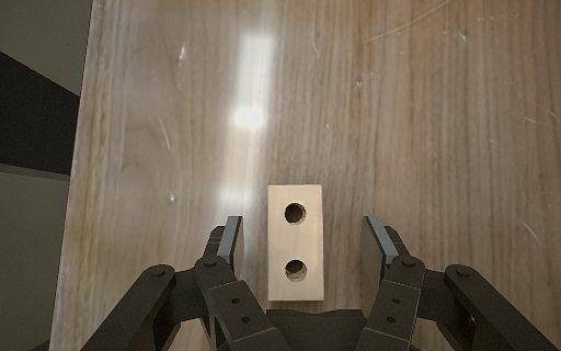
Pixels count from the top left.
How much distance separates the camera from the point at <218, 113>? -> 244 millimetres
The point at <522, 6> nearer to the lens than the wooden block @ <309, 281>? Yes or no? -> No
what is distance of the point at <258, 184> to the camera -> 240 millimetres
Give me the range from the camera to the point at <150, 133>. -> 243 millimetres
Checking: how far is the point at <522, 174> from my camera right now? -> 241 millimetres
